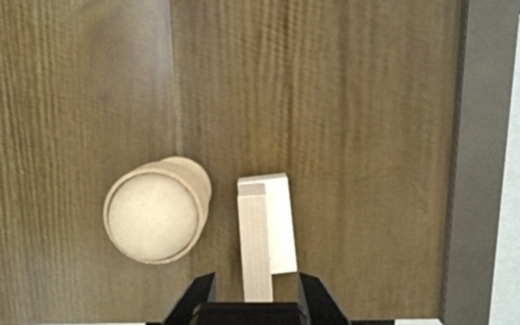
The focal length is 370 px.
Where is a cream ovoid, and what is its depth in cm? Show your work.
Location: (149, 209)
Endpoints: (121, 186), (183, 247)
Span in the image = sqrt((183 - 121)**2 + (247 - 186)**2) = 87 px
Real span ~ 4.0 cm
Depth = focal length * real span / span in the image = 370 * 4.0 / 87 = 17.0 cm
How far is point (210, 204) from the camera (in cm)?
23.7
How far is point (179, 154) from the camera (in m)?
0.232
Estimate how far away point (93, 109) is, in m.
0.227
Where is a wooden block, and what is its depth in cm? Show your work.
Location: (249, 205)
Endpoints: (241, 243), (268, 242)
Span in the image = sqrt((268 - 241)**2 + (243 - 242)**2) = 27 px
Real span ~ 1.5 cm
Depth = focal length * real span / span in the image = 370 * 1.5 / 27 = 20.6 cm
